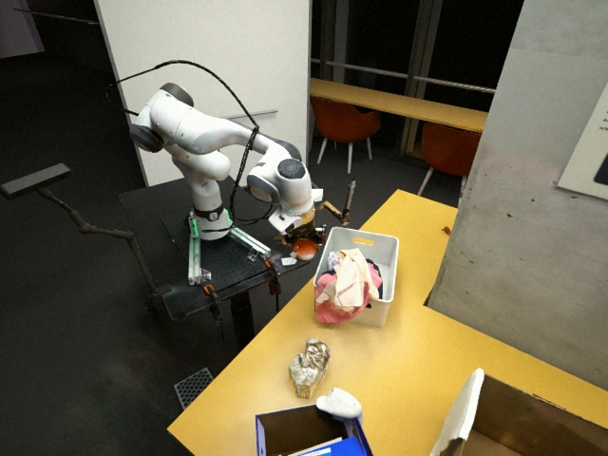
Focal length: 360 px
Prompt: depth check: the surface at 66,348 vs the cream cloth at pixel 348,293, which is farther
Answer in JSON.
Response: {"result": "surface at 66,348"}

Prompt: depth check: the surface at 304,281 vs the surface at 447,260, which is farther
Answer in JSON.
Response: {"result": "surface at 304,281"}

Prompt: depth check: the surface at 467,263 vs the surface at 441,434, which is farther
Answer in JSON.
Response: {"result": "surface at 467,263"}

Prompt: Based on this photo, what's the distance between the surface at 304,281 and the cream cloth at pixel 348,293 (m)? Answer in JSON.
Response: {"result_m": 1.45}

Prompt: How far is the surface at 223,133 from me, looking through this camera (m)? Answer in JSON.
Response: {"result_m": 0.98}

Prompt: What is the distance between the camera and the surface at 578,264 (m)? Answer in JSON.
Response: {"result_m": 1.05}

Prompt: Please estimate how far the surface at 578,264 lies from the surface at 66,348. [m] Answer in JSON.
Response: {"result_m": 2.53}

Prompt: what is distance between the surface at 441,434 and the surface at 447,260
[m] Answer in JSON.
Response: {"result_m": 0.56}

